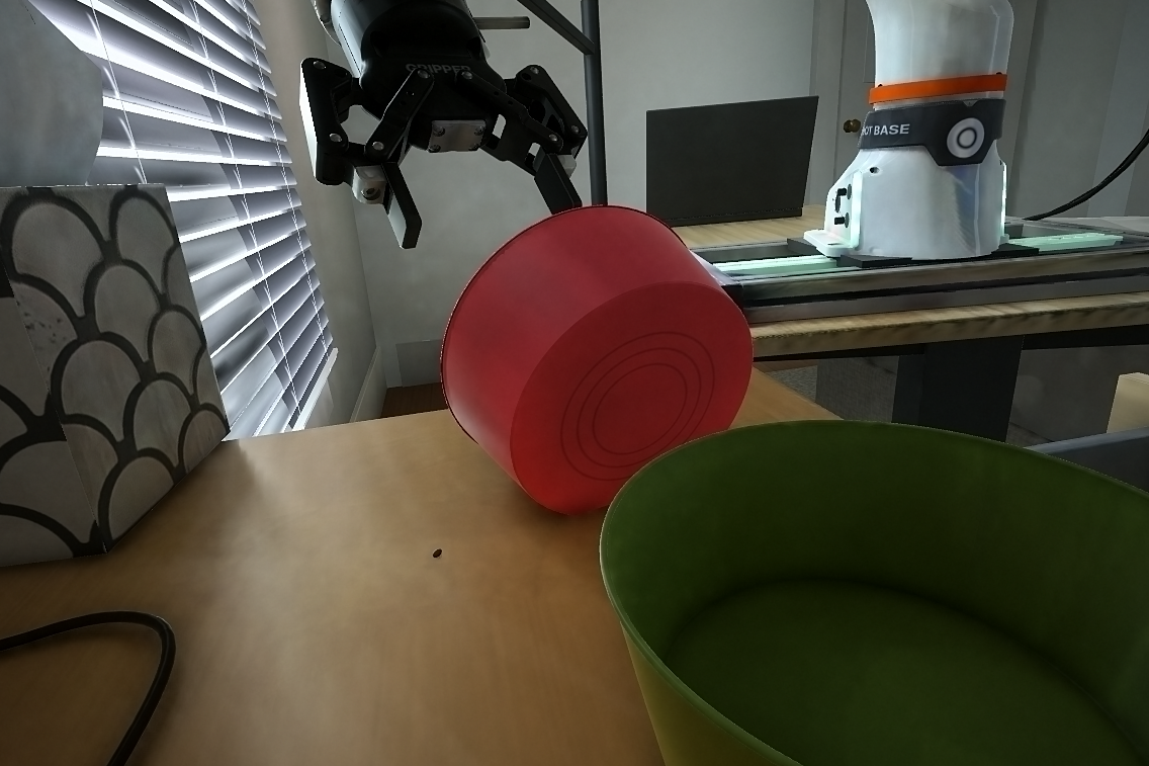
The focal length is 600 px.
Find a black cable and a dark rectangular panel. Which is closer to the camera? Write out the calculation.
Black cable: at (26, 637), depth ≈ 17.9 cm
Dark rectangular panel: at (690, 186), depth ≈ 135.5 cm
Compare the depths: 17.9 < 135.5
Answer: black cable
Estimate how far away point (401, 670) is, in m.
0.16
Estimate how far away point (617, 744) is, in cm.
13.7
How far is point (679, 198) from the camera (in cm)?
136.9
